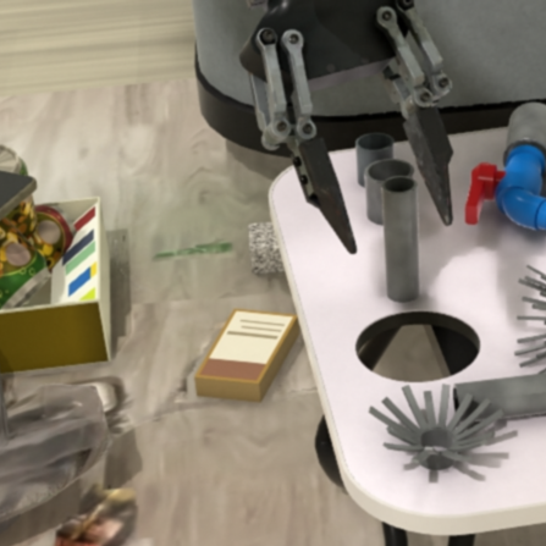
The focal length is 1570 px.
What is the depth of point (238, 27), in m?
1.451
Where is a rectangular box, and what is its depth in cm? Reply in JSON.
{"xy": [237, 354], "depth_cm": 131.9}
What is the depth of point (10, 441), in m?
1.160
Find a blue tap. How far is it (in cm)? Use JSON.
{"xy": [529, 207], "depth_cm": 100.6}
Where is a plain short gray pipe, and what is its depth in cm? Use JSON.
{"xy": [397, 188], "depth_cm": 94.4}
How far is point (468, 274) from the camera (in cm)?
99.0
